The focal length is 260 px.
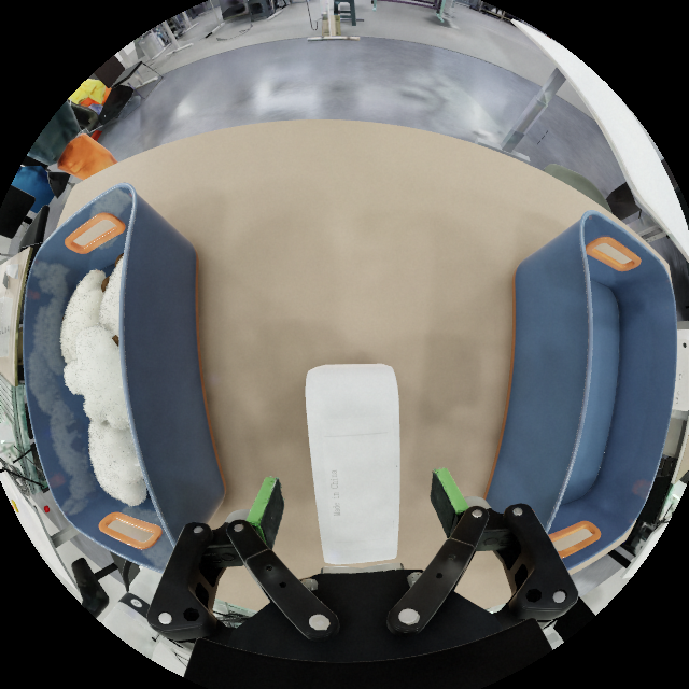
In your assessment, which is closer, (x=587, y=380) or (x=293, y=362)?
(x=587, y=380)

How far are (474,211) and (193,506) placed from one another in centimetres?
33.4

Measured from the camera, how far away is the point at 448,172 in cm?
19.6

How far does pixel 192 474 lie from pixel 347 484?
114 mm

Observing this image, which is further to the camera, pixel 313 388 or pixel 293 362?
pixel 293 362

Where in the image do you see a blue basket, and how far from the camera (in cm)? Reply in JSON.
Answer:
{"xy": [620, 365], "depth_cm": 17.3}

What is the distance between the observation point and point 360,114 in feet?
3.63

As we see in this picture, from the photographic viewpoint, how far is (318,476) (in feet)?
0.40

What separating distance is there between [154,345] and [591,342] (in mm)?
259

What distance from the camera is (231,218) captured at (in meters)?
0.20

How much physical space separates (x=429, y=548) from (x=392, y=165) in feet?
1.23

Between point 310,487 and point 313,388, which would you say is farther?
point 310,487

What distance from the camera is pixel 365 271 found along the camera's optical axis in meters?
0.19

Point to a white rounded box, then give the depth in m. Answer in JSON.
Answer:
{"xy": [354, 477], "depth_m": 0.121}

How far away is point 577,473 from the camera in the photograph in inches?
6.80

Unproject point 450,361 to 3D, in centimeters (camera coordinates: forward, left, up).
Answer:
(19.1, -8.5, -1.3)

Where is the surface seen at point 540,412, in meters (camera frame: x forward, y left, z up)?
(0.136, -0.136, -0.047)

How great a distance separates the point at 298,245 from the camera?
0.20 meters

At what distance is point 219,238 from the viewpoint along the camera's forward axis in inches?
7.77
